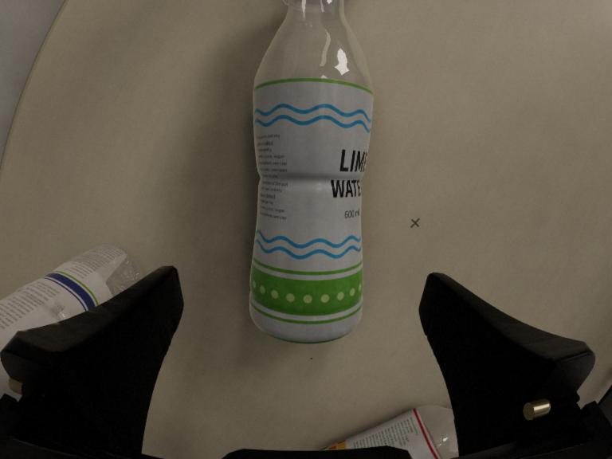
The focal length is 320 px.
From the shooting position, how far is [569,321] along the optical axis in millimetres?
249

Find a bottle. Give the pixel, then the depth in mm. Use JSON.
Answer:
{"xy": [301, 229], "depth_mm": 158}

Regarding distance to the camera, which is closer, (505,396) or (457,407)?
(505,396)

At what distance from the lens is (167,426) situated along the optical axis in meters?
0.269

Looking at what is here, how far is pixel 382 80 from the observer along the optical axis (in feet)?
0.665

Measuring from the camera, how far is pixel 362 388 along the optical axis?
0.256 metres

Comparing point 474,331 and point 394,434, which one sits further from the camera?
point 394,434

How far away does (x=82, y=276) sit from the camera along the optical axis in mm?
163

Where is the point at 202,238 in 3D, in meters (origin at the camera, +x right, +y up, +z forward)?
(-0.076, -0.007, 0.226)

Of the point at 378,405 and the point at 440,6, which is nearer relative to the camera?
the point at 440,6

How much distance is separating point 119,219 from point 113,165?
0.043 m

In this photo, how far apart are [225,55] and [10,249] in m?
0.287

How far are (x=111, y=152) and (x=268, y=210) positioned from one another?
148mm

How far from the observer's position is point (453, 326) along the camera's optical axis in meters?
0.098

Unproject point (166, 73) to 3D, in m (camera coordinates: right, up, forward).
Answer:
(-0.102, 0.114, 0.199)

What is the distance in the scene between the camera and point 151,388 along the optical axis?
0.090m

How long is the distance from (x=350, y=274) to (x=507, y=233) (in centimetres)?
15.6

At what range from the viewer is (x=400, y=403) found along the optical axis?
0.860 feet
